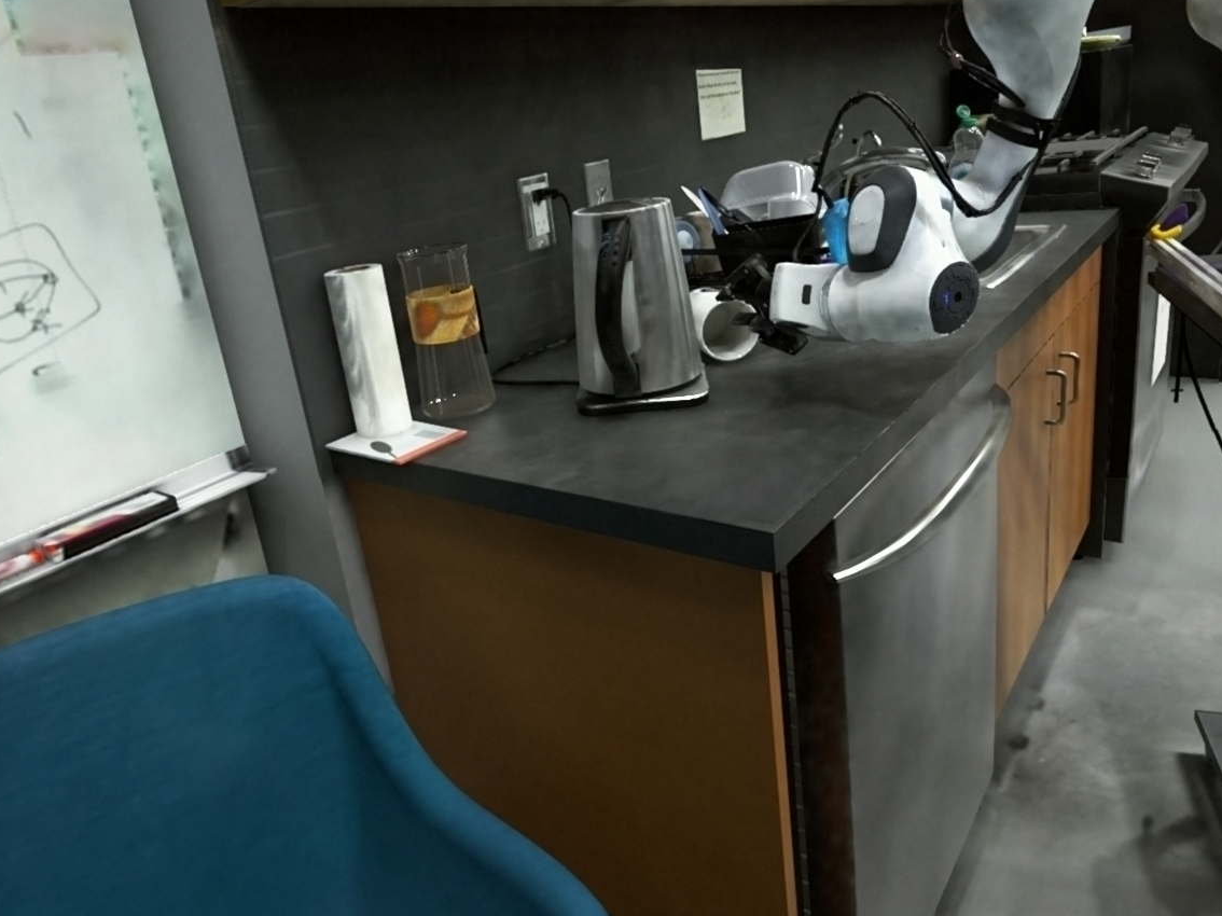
[request] What's the span of the paper towel roll at column 384, row 416 along its longest direction in mm? Just the number.
[reply] 213
[request] Width of the paper towel roll at column 384, row 416 please. (Unit: mm) Just the number.
[reply] 68
[request] Give the true size of the silver electric kettle at column 663, row 356 along its longest axis. (Unit: mm) Just the number.
[reply] 236
